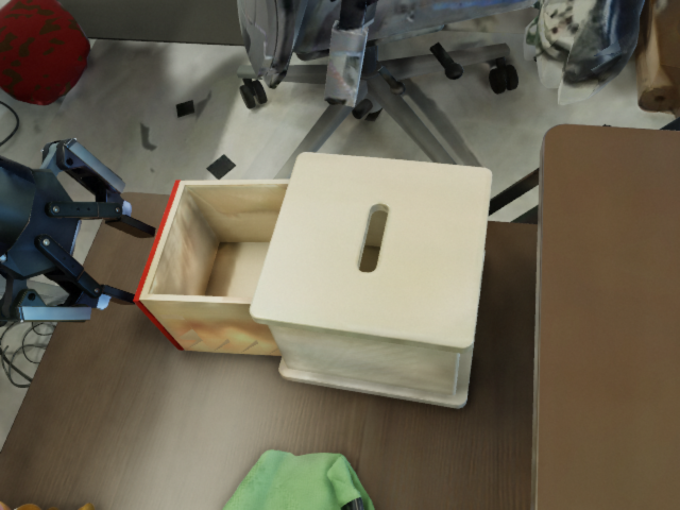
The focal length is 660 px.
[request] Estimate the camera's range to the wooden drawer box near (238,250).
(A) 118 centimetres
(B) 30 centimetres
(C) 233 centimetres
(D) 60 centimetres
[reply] (D) 60 centimetres
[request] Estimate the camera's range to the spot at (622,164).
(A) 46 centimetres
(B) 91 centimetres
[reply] (A) 46 centimetres
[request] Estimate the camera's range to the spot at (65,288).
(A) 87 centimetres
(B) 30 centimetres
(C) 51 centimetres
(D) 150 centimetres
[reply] (C) 51 centimetres
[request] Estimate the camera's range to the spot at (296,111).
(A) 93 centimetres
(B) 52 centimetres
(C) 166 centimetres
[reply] (C) 166 centimetres
